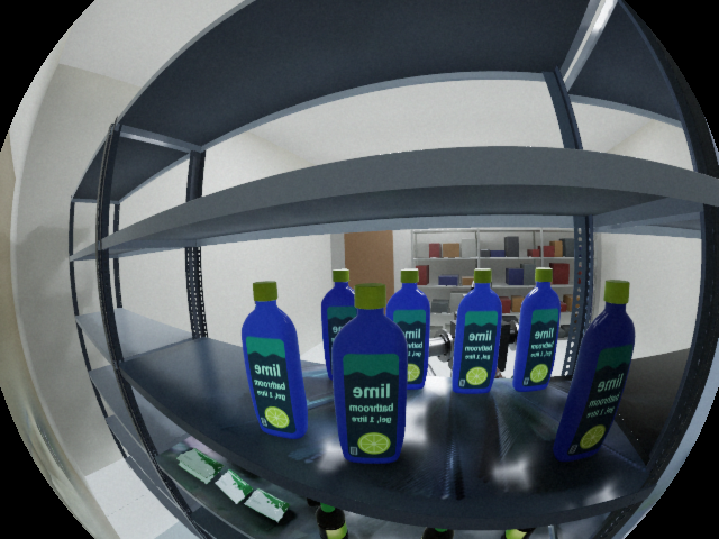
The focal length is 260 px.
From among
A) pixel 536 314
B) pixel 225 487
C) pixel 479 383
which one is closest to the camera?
pixel 536 314

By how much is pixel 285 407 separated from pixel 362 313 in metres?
0.209

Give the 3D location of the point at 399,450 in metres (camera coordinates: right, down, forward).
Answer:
(0.057, 0.260, 0.307)

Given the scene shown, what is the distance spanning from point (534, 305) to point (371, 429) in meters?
0.379

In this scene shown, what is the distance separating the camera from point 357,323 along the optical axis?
0.980 ft

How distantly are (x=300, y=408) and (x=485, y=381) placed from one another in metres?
0.371

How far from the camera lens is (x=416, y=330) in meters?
0.513

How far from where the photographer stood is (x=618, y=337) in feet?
0.649

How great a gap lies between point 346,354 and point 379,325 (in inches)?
2.08

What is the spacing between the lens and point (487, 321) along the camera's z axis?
45.8cm

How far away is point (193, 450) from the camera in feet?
1.945

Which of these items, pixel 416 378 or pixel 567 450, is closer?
pixel 567 450

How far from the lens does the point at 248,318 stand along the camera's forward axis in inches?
14.22

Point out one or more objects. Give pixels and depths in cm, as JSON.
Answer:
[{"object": "blue bottle", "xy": [472, 335], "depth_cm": 46.8}, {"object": "green white packet", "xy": [278, 510], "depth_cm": 45.4}]

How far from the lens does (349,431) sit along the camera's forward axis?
30.4cm

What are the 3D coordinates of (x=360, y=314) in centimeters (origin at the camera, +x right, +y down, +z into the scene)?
(0.1, 5.3, 30.2)

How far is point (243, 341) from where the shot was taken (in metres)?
0.366
